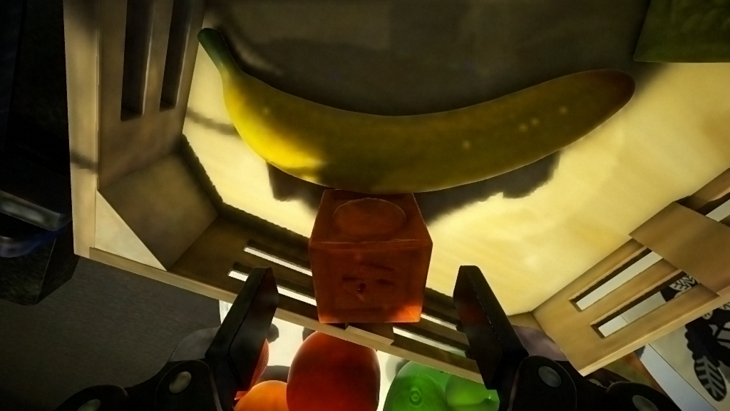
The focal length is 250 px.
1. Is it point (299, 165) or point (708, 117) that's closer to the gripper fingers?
point (299, 165)
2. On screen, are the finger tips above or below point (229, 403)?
above
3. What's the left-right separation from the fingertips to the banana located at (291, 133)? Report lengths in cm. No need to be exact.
left by 3 centimeters
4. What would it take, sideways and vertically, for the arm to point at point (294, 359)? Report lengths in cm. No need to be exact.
left by 6 centimeters, then down by 12 centimeters
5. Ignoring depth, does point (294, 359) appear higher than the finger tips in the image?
no
